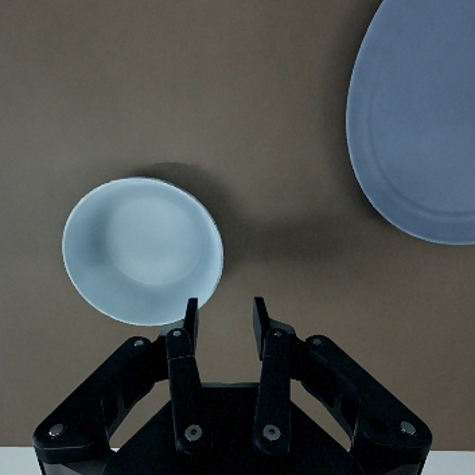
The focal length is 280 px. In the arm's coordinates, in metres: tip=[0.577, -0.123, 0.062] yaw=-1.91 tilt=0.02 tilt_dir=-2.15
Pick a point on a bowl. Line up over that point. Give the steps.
Bowl: pixel (163, 232)
Spot straight below the gripper: (222, 263)
Offset right in the image: about -0.052 m
Offset up in the image: about 0.033 m
Image right, in the arm's axes = (cos(yaw), sin(yaw)) = (cos(-1.91), sin(-1.91)) = (-0.333, -0.943)
Image up, in the arm's axes = (-sin(yaw), cos(yaw)) = (0.943, -0.333)
Move = offset right * image right + offset up * image up = -0.052 * (-0.333, -0.943) + 0.033 * (0.943, -0.333) = (0.048, 0.038) m
New position = tip + move = (0.577, -0.123) + (0.048, 0.038) = (0.625, -0.085) m
Length of the move = sqrt(0.048^2 + 0.038^2) = 0.061 m
Already lined up (within 0.02 m)? 0.061 >= 0.02, so no
